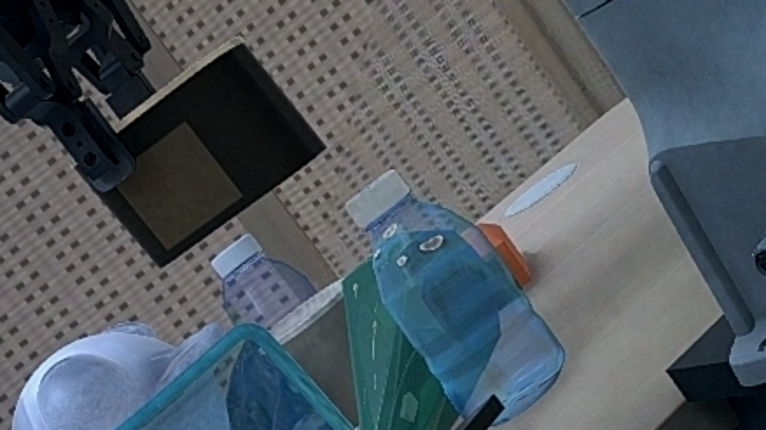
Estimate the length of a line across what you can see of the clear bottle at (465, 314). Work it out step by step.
True span ≈ 11.7 cm
Endpoints: (391, 207), (529, 406)
Span in the image = √((529 - 391)² + (406 - 207)²) = 242 px
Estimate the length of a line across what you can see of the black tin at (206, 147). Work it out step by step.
True span ≈ 9.7 cm
Endpoints: (115, 217), (281, 90)
Span in the image = √((281 - 115)² + (217 - 90)²) = 209 px
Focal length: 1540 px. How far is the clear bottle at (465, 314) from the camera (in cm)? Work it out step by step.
Depth = focal length × true span / span in the image = 1540 × 11.7 / 242 = 74.5 cm
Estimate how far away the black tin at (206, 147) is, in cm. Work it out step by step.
Depth = focal length × true span / span in the image = 1540 × 9.7 / 209 = 71.5 cm
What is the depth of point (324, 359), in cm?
93.1
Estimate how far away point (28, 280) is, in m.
1.88
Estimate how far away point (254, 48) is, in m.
1.78
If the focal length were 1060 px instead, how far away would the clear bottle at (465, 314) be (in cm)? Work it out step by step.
Depth = focal length × true span / span in the image = 1060 × 11.7 / 242 = 51.2 cm
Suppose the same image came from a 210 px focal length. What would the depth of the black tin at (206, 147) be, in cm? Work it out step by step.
Depth = focal length × true span / span in the image = 210 × 9.7 / 209 = 9.7 cm
